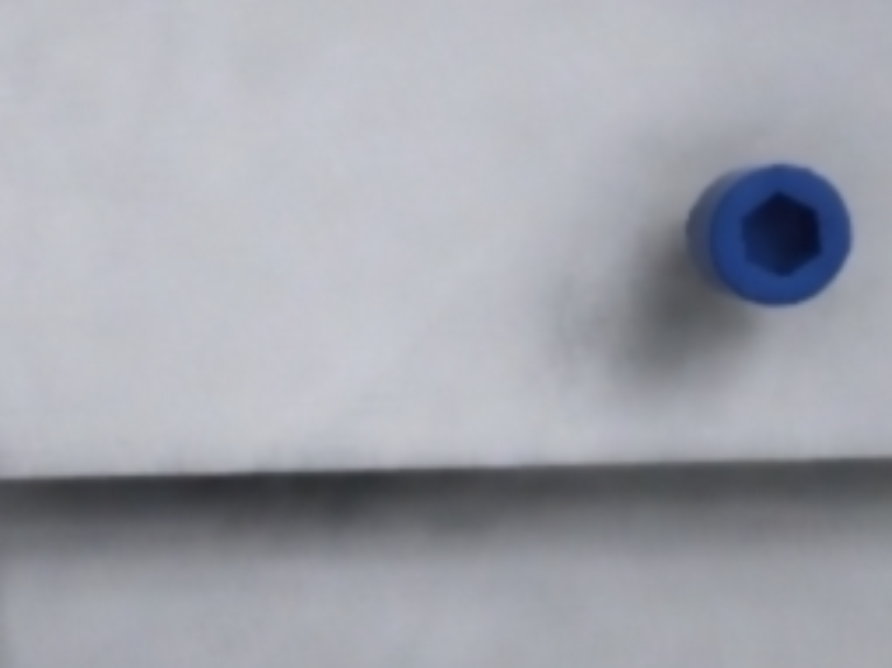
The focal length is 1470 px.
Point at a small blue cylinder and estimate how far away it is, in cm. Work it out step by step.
Pixel: (739, 250)
Edge pixels: (686, 236), (853, 236)
Size in pixels = 853 - 686 = 167 px
Actual size ≈ 1.4 cm
Distance from the camera = focal length · actual size / size in pixels = 1470 · 1.4 / 167 = 12.3 cm
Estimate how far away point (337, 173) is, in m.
0.14
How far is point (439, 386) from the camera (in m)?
0.14
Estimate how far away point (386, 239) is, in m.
0.14
